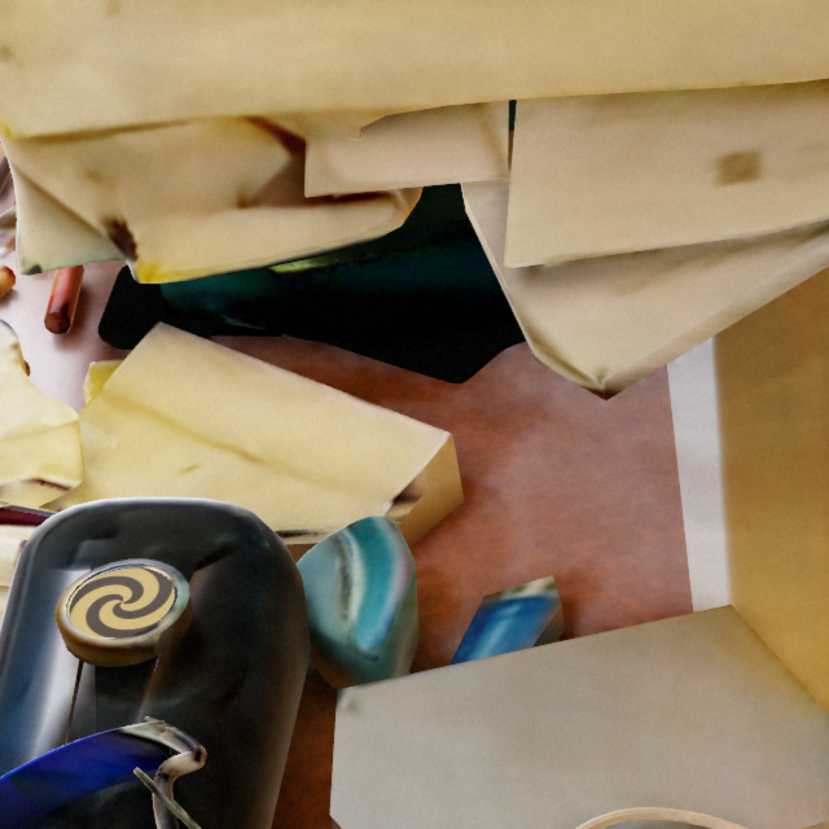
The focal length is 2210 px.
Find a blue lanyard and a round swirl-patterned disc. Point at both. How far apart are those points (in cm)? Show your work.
Blue lanyard: pixel (124, 759), depth ~ 53.1 cm
Round swirl-patterned disc: pixel (128, 632), depth ~ 57.1 cm
Difference across the image ~ 2.7 cm
Depth difference = 57.1 - 53.1 = 4.0 cm
Total distance = sqrt(difference across the image**2 + depth difference**2) = sqrt(2.7**2 + 4.0**2) = 4.8 cm
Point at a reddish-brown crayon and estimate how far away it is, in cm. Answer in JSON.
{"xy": [61, 290], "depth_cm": 81.7}
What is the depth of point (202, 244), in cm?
70.7
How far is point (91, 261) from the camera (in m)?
0.729
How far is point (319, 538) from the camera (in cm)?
67.1
